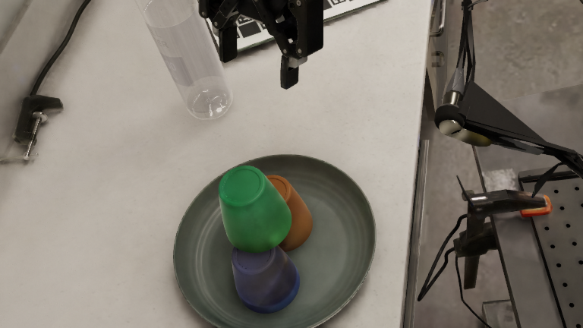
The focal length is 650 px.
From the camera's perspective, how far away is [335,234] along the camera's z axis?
809 millimetres

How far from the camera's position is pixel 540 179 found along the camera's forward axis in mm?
469

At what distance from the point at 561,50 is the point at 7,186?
169.8 cm

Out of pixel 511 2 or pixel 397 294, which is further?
pixel 511 2

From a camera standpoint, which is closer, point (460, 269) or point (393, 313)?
point (393, 313)

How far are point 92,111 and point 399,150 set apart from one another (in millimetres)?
484

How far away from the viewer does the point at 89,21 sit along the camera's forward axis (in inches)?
45.58

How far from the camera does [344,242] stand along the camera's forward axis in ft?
2.628

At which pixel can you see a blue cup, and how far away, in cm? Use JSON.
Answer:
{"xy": [264, 278], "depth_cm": 71.8}

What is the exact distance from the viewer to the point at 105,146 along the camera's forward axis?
976mm

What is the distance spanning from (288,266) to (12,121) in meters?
0.542

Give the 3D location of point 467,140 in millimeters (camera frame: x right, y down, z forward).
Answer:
(119, -16, 442)

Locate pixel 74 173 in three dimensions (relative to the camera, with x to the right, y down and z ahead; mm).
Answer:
(-318, 14, 957)

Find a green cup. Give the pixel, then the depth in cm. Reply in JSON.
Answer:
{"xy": [243, 202], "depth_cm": 67.0}

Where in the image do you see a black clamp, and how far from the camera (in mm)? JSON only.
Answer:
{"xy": [24, 125], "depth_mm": 1001}

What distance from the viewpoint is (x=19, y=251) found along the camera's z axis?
0.893 m

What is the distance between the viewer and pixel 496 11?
7.178 feet

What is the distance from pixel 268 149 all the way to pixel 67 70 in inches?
16.04

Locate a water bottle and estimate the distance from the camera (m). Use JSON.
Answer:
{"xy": [196, 80], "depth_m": 0.890}

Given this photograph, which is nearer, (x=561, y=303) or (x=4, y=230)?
(x=561, y=303)

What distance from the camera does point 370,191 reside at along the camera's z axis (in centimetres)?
84.4
